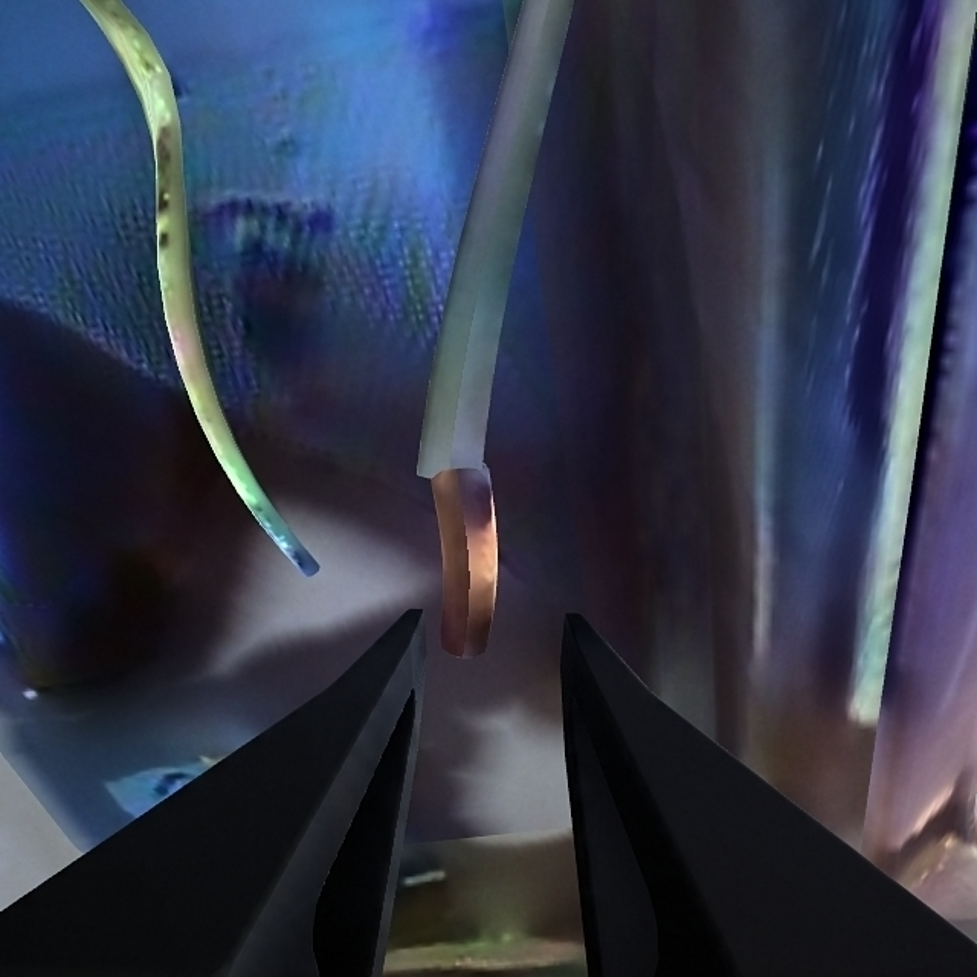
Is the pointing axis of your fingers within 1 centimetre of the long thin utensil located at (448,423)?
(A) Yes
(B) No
(B) No
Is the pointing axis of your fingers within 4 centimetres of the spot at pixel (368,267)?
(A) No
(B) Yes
(A) No
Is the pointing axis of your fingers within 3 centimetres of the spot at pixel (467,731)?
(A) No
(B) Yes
(A) No
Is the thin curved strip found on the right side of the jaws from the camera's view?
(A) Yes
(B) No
(B) No
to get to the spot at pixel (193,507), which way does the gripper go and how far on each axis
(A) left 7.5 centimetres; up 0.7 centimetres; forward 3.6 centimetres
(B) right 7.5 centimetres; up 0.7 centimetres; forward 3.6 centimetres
(A) left 7.5 centimetres; up 0.7 centimetres; forward 3.6 centimetres
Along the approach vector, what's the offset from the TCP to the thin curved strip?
2.4 centimetres
